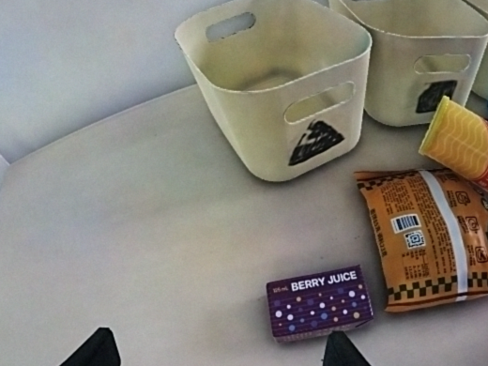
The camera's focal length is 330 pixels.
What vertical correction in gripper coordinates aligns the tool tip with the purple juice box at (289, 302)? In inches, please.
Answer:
down 3.2 in
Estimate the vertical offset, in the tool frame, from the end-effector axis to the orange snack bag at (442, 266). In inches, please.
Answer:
down 1.7 in
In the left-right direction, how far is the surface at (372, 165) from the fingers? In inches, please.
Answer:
right 6.5 in
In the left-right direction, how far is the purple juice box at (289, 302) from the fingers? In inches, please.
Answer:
right 2.0 in
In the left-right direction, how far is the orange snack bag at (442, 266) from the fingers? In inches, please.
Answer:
right 7.4 in
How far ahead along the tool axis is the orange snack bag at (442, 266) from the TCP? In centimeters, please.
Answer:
12.7 cm
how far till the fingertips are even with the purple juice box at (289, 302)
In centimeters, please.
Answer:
13.4 cm
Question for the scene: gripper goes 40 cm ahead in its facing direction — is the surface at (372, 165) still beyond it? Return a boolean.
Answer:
false
